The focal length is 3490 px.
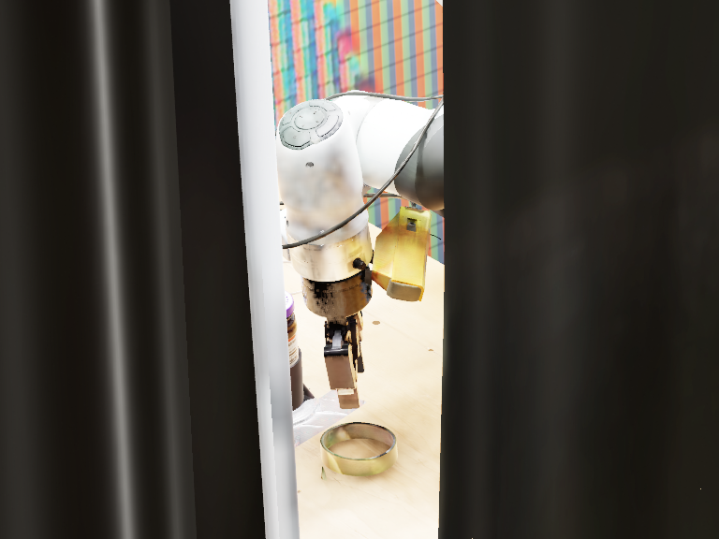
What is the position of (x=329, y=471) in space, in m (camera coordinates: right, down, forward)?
(-0.033, 0.220, 3.800)

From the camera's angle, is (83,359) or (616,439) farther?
(616,439)

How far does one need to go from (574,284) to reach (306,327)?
0.973 metres

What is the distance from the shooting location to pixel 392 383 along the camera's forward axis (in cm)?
395.9

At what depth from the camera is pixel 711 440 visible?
3.366m

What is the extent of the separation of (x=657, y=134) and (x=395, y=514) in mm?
736

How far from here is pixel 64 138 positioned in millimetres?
2667

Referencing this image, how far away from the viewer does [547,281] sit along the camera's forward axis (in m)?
3.088

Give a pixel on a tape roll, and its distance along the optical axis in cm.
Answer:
(352, 431), 384.9 cm

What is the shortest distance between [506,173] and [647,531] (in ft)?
1.697

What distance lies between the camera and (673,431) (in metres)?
3.316

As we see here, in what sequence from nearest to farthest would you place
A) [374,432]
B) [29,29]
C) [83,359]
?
[29,29] → [83,359] → [374,432]

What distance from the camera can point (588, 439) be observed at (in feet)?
10.620

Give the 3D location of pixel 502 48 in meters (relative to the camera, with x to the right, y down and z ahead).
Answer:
(0.119, -0.185, 2.919)

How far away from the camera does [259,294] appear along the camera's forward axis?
276.8 cm

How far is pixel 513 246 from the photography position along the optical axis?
3.027 meters

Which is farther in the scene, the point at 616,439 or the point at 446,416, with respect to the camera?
the point at 616,439

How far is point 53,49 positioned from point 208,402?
2.081 feet
